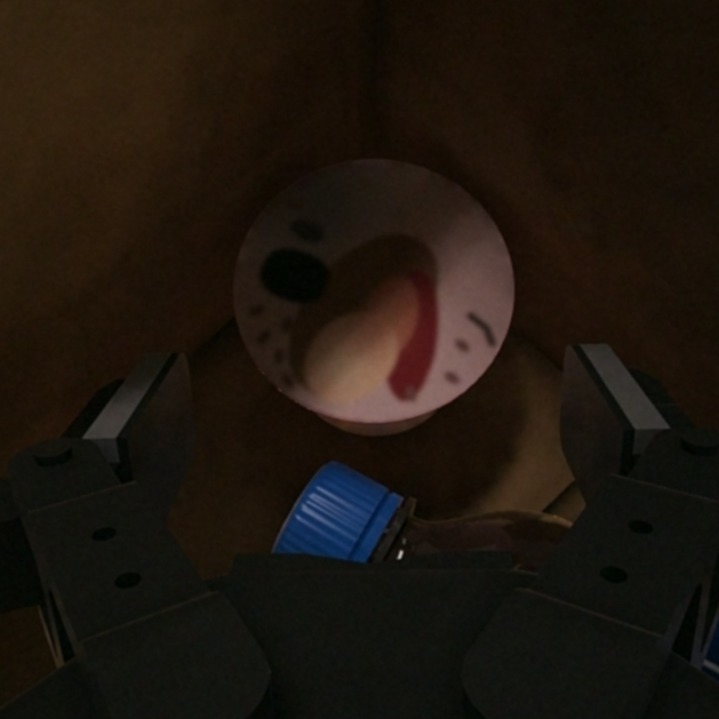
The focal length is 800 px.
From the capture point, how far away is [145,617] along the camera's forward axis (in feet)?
0.224

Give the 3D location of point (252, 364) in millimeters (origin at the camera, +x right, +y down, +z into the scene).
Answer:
(-30, 1, 225)

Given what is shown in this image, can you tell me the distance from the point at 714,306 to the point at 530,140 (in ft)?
0.150

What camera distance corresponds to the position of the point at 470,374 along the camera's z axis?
169 millimetres

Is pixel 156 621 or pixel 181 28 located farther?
pixel 181 28

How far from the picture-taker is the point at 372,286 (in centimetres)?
17.5

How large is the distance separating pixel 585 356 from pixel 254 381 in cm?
10.8

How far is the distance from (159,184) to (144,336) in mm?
54

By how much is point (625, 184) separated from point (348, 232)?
0.205 feet

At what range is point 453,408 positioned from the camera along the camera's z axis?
0.220m

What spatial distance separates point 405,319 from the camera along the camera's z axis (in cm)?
17.2

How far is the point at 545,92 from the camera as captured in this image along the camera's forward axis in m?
0.138

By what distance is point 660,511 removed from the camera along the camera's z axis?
0.084m

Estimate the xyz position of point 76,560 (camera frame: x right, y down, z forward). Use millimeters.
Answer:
(-28, 20, 79)

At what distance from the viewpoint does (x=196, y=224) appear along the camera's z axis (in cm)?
17.0

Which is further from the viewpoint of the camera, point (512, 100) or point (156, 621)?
point (512, 100)

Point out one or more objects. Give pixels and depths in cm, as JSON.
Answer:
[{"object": "pink round container", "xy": [318, 272], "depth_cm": 17.6}]

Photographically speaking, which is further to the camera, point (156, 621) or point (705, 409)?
point (705, 409)
